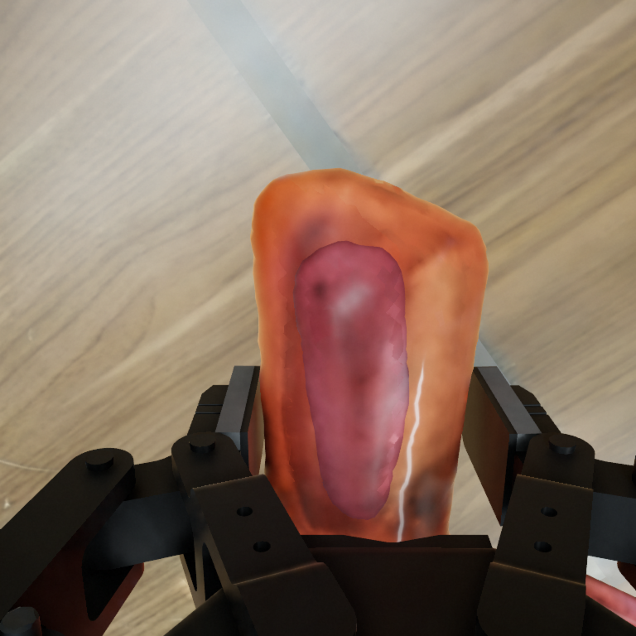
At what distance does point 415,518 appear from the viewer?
0.509ft

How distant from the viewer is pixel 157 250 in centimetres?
33.8

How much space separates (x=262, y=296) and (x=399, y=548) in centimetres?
6.0

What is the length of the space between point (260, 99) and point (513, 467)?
0.714ft

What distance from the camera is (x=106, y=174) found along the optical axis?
12.82 inches

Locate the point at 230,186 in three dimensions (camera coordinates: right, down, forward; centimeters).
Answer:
(-4.0, -5.9, 32.7)

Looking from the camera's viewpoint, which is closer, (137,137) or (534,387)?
(137,137)

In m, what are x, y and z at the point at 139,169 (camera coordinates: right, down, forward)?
(-0.080, -0.067, 0.325)

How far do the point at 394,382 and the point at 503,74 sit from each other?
21.5 cm

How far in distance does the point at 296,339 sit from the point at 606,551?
0.071 m

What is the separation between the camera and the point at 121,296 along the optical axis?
346 mm

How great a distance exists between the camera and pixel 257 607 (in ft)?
0.287

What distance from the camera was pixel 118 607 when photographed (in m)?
0.130

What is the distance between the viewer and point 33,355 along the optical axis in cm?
35.7

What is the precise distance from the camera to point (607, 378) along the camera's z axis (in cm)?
35.7

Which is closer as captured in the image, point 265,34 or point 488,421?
point 488,421

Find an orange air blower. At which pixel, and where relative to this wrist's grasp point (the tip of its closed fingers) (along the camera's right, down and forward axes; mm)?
(368,267), offset (-2, -31, -46)

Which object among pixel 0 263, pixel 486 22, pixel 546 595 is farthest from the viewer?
pixel 0 263
